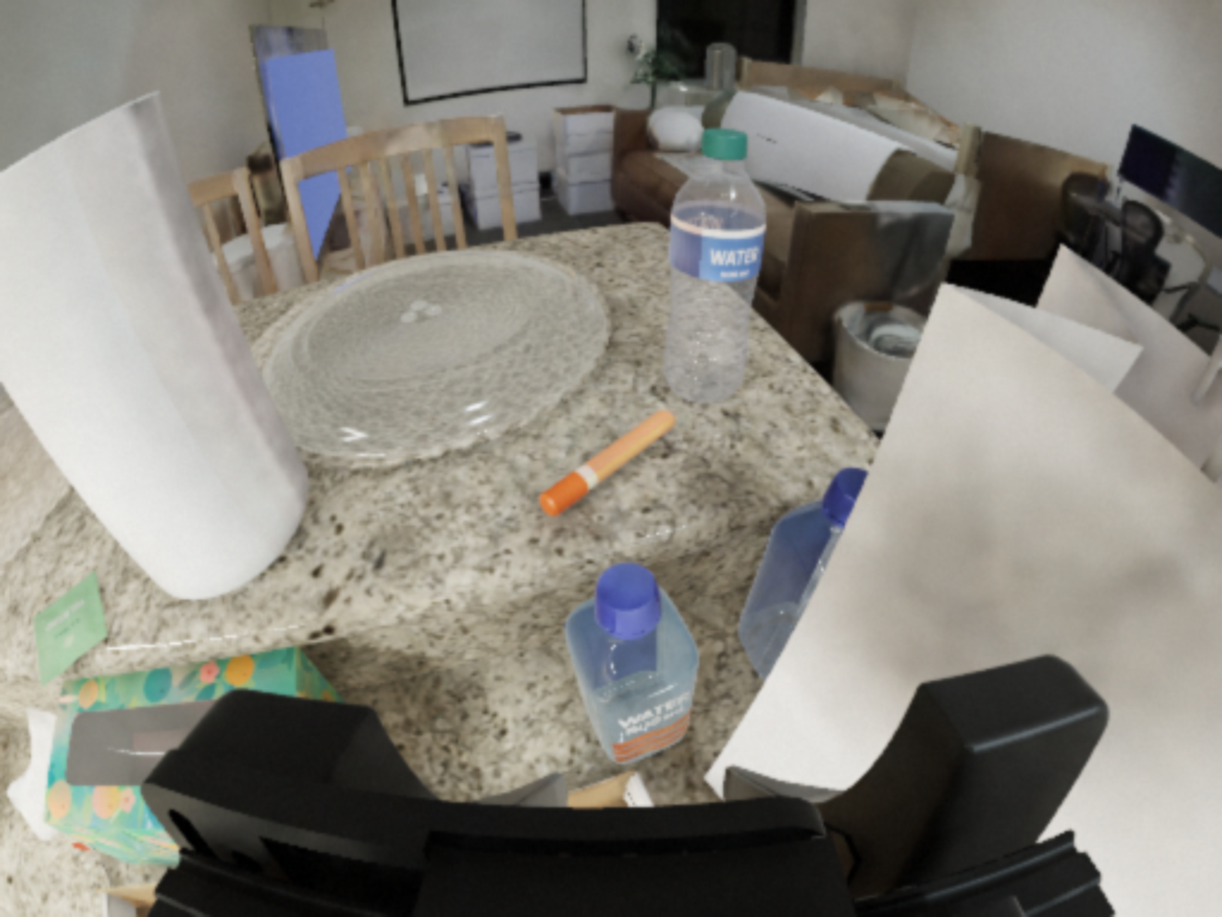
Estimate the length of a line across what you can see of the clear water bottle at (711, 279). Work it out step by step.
True size ≈ 5.8 cm
Edge pixels: (671, 277), (756, 282)
Apparent size = √((756 - 671)² + (282 - 277)²) = 85 px
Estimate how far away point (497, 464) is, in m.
0.388
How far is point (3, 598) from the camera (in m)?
0.275
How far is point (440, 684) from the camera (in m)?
0.387
